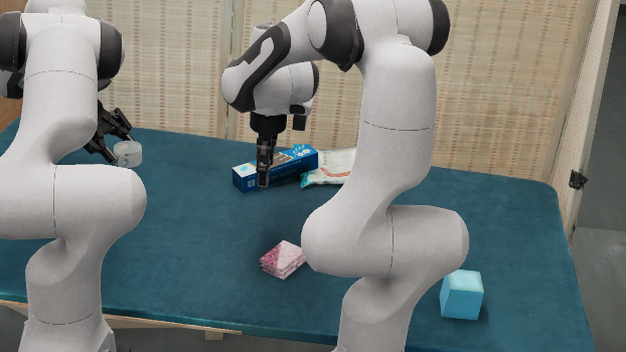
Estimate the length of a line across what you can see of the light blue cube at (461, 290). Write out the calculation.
True size ≈ 9.6 cm
Edge pixels: (459, 318), (463, 270)
Size in pixels = sqrt((463 - 459)^2 + (318 - 270)^2) = 48 px
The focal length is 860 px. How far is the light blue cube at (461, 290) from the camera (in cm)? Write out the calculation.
Distance from the camera = focal length * true size / size in pixels = 860 * 9.6 / 48 = 172.0 cm
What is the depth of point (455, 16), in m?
2.297
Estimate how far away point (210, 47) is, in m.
2.255
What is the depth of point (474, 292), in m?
1.689
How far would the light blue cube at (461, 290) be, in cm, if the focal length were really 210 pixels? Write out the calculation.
Distance from the camera = focal length * true size / size in pixels = 210 * 9.6 / 48 = 42.0 cm
